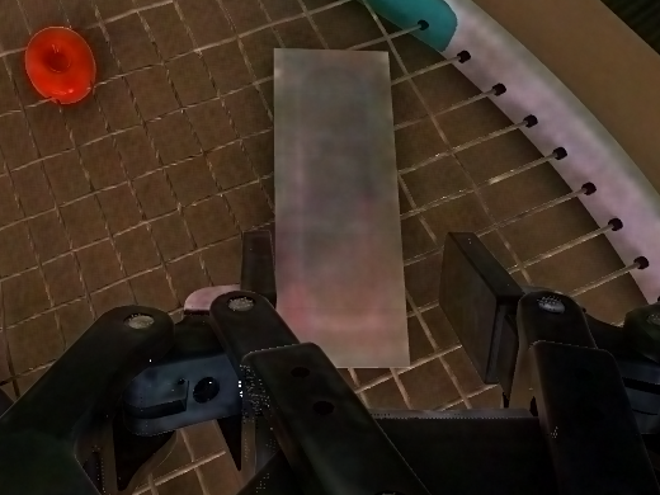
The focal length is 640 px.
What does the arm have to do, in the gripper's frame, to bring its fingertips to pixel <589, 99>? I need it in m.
right 0.085 m, up 0.032 m and forward 0.053 m
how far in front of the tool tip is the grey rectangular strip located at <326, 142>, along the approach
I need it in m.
roughly 0.025 m
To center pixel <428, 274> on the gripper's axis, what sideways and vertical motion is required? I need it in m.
right 0.025 m and down 0.012 m
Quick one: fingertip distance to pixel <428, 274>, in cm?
roughly 3.1 cm
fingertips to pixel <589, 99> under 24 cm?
yes
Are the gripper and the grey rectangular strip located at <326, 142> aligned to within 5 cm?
yes
